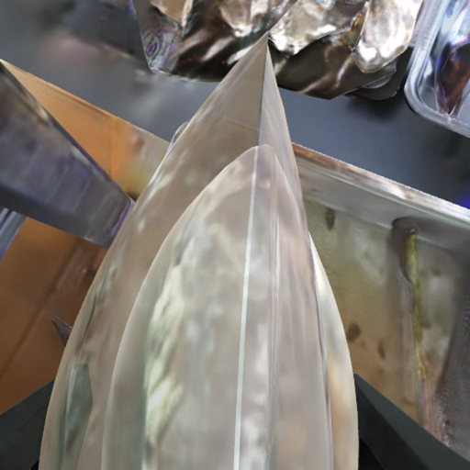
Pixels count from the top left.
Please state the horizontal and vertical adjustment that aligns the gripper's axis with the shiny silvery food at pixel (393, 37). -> right: 7.0 in, then up: 3.9 in
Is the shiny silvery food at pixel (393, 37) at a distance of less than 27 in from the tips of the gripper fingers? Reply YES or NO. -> YES
